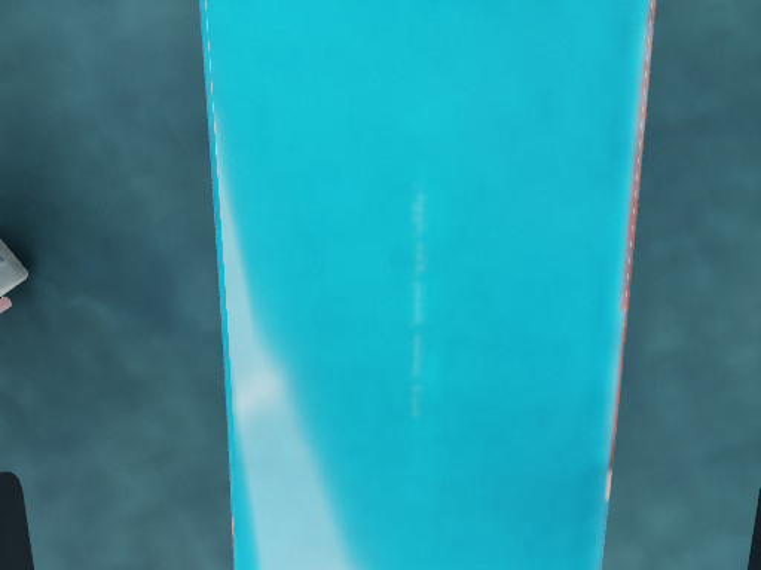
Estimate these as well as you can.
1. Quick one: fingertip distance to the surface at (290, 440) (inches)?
Roughly 0.7 in.
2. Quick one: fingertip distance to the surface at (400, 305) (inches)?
Roughly 1.0 in.
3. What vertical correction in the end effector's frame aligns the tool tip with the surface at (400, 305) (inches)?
0.9 in up.
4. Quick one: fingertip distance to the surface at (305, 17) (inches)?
Roughly 2.4 in.
